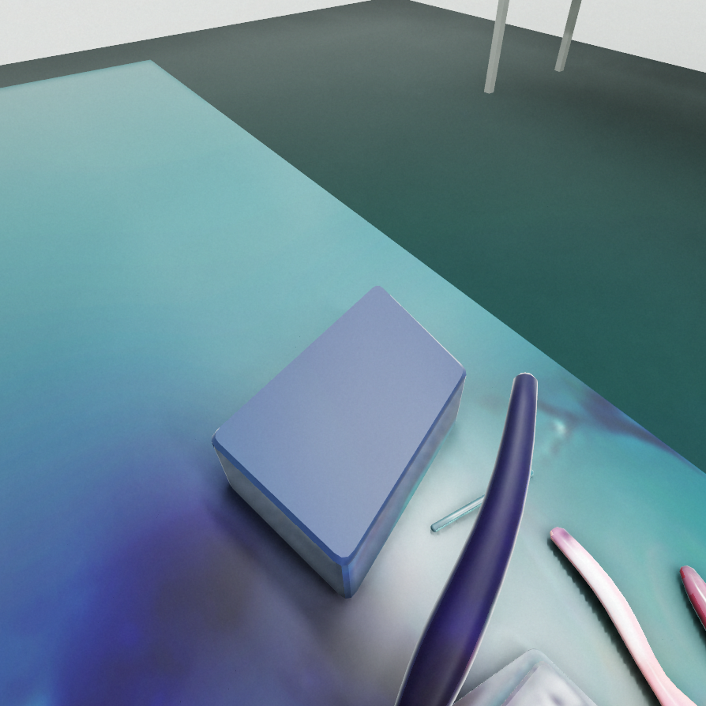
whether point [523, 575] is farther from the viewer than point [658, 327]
no
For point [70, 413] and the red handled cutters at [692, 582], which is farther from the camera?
point [70, 413]
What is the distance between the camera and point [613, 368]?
1.301 meters
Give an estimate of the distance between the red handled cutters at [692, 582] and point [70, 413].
0.432 meters
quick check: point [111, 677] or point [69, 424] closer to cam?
point [111, 677]
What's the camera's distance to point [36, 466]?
0.343 meters
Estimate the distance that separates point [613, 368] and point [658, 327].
0.250 meters
